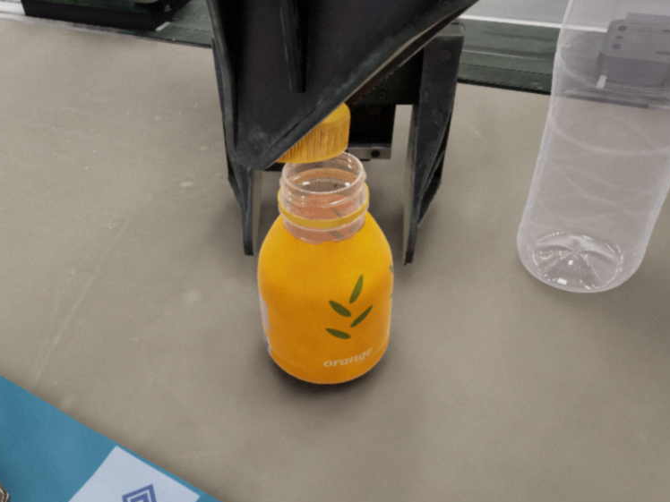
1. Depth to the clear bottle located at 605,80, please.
around 304 mm
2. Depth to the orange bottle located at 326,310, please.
around 293 mm
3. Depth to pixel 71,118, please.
around 556 mm
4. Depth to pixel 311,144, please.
around 208 mm
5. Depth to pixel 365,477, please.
around 292 mm
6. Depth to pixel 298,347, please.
around 311 mm
